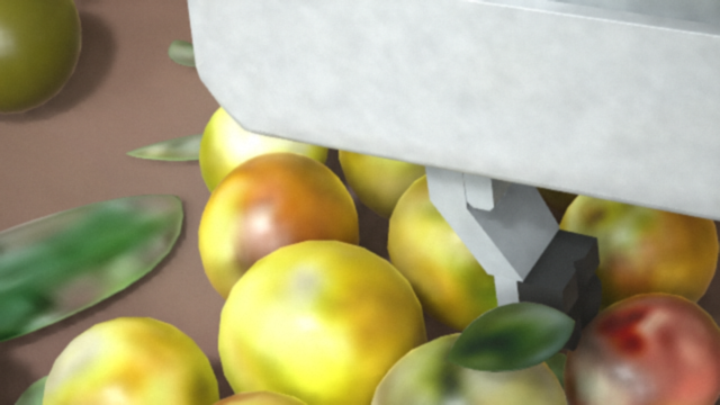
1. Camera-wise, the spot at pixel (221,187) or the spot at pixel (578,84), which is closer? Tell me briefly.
The spot at pixel (578,84) is nearer the lens.
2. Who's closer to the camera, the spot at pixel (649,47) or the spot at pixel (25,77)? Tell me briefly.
The spot at pixel (649,47).
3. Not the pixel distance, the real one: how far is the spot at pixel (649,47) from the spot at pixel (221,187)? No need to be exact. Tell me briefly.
The distance is about 13 cm.
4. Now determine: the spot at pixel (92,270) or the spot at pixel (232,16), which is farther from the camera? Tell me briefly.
The spot at pixel (92,270), I'd say.
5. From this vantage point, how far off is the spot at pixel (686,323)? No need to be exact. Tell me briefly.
About 37 cm from the camera.
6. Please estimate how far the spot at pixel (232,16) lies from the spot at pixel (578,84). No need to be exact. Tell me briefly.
Somewhere around 7 cm.
